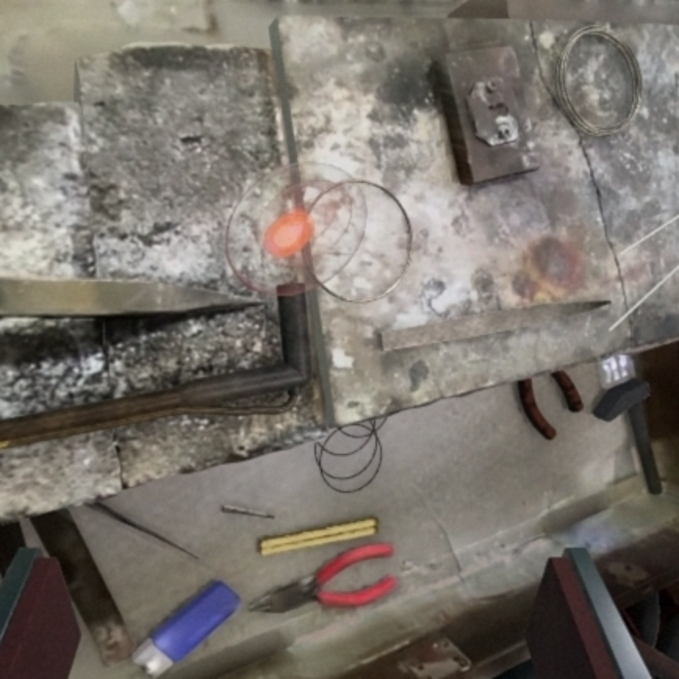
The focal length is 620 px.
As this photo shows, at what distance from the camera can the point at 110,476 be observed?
27.3cm

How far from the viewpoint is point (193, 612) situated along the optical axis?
498 millimetres

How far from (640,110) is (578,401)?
1.072ft

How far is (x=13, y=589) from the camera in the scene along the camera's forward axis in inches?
3.84

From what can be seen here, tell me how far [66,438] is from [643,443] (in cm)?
61.1

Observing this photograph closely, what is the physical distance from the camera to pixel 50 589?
0.333ft

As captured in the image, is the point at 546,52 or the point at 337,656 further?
the point at 337,656

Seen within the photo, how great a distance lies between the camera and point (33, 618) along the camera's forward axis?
95mm

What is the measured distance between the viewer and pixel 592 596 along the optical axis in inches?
4.00

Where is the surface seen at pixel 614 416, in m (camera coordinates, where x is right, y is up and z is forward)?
(0.276, -0.075, 0.652)

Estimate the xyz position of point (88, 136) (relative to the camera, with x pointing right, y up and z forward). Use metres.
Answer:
(-0.111, 0.090, 0.259)

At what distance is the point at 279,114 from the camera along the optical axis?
0.29 meters

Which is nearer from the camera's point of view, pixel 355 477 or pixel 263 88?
pixel 263 88

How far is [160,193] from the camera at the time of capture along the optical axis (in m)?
0.27

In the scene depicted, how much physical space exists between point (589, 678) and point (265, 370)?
211 millimetres

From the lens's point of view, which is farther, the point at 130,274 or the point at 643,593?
the point at 643,593

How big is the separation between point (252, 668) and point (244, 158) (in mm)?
435
